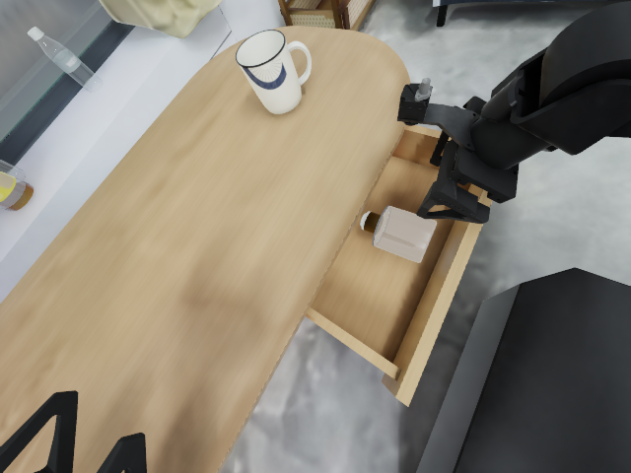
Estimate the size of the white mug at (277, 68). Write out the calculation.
True size: about 10.2 cm
Endpoints: (251, 85), (308, 50)
Apparent size = sqrt((308 - 251)^2 + (85 - 50)^2) = 67 px
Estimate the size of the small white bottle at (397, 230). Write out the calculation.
True size: about 9.7 cm
Endpoints: (366, 218), (428, 242)
Apparent size = sqrt((428 - 366)^2 + (242 - 218)^2) = 66 px
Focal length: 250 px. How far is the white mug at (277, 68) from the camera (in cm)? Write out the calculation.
Distance = focal length * true size / apparent size = 250 * 10.2 / 67 = 38.1 cm
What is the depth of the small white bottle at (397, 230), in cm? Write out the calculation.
Distance = focal length * true size / apparent size = 250 * 9.7 / 66 = 36.7 cm
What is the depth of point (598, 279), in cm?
40.7
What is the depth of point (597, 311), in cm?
39.2
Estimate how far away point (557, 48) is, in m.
0.181
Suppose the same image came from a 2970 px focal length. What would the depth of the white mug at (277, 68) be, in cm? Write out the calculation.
Distance = focal length * true size / apparent size = 2970 * 10.2 / 67 = 452.1 cm
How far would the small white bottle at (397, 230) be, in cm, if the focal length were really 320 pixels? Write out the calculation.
Distance = focal length * true size / apparent size = 320 * 9.7 / 66 = 47.0 cm
